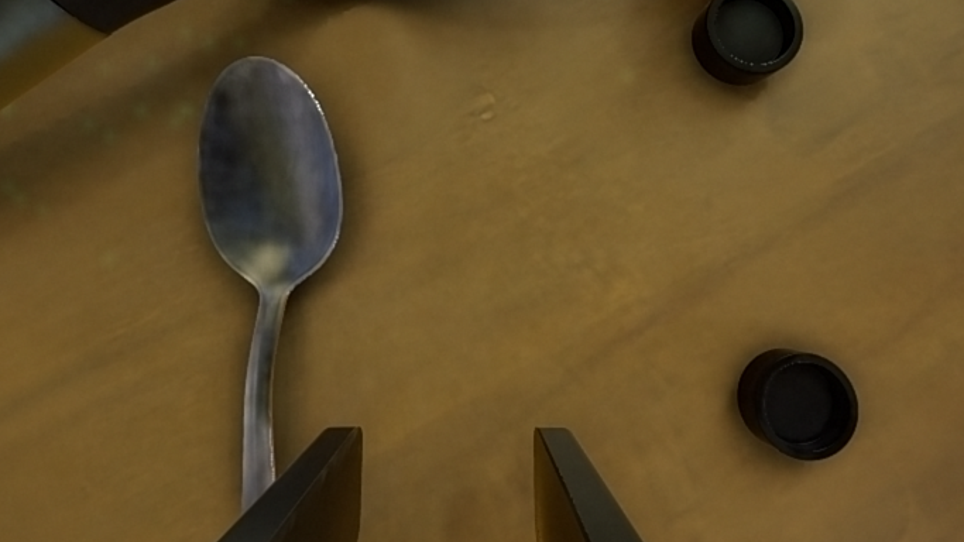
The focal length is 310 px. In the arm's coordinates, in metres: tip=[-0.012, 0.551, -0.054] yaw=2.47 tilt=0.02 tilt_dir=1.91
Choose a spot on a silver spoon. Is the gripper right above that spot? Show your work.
Silver spoon: pixel (282, 209)
Going straight down, the gripper lands at: (453, 403)
Offset right in the picture ≈ -0.053 m
Offset up in the picture ≈ 0.060 m
Picture right, in the arm's axes = (cos(yaw), sin(yaw)) = (cos(2.47), sin(2.47)) = (-0.783, 0.622)
Picture up, in the arm's axes = (-sin(yaw), cos(yaw)) = (-0.622, -0.783)
Move = offset right * picture right + offset up * picture up = -0.053 * (-0.783, 0.622) + 0.060 * (-0.622, -0.783) = (0.004, -0.080) m
Goal = tip + move = (-0.012, 0.551) + (0.004, -0.080) = (-0.008, 0.471) m
Length of the move = sqrt(0.004^2 + (-0.080)^2) = 0.080 m
Lined up (within 0.02 m)? 0.080 >= 0.02, so no
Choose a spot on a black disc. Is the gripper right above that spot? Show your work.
Black disc: pixel (752, 35)
Going straight down, the gripper lands at: (453, 403)
Offset right in the picture ≈ 0.098 m
Offset up in the picture ≈ 0.118 m
Picture right, in the arm's axes = (cos(yaw), sin(yaw)) = (cos(2.47), sin(2.47)) = (-0.783, 0.622)
Picture up, in the arm's axes = (-sin(yaw), cos(yaw)) = (-0.622, -0.783)
Move = offset right * picture right + offset up * picture up = 0.098 * (-0.783, 0.622) + 0.118 * (-0.622, -0.783) = (-0.150, -0.031) m
Goal = tip + move = (-0.012, 0.551) + (-0.150, -0.031) = (-0.162, 0.520) m
Length of the move = sqrt((-0.150)^2 + (-0.031)^2) = 0.153 m
Lined up (within 0.02 m)? 0.153 >= 0.02, so no
